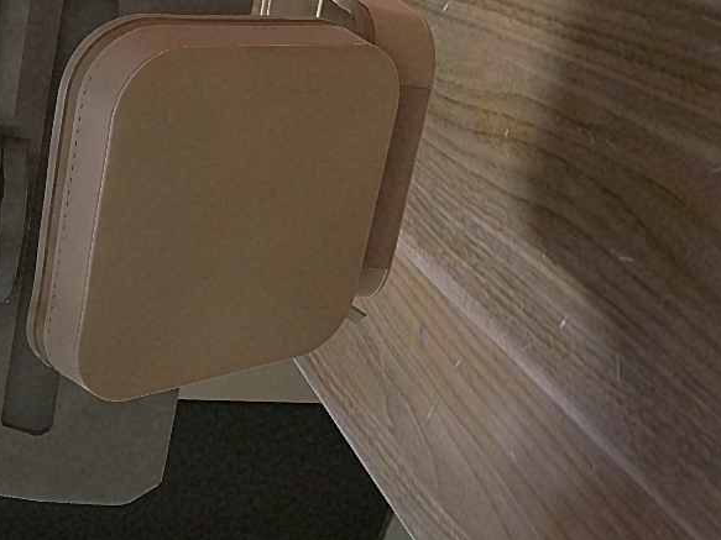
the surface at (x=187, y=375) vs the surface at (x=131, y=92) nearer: surface at (x=131, y=92)
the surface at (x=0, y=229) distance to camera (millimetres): 385
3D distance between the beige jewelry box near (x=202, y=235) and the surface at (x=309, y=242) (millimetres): 41
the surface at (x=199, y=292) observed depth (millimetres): 365
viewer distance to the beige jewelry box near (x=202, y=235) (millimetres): 357
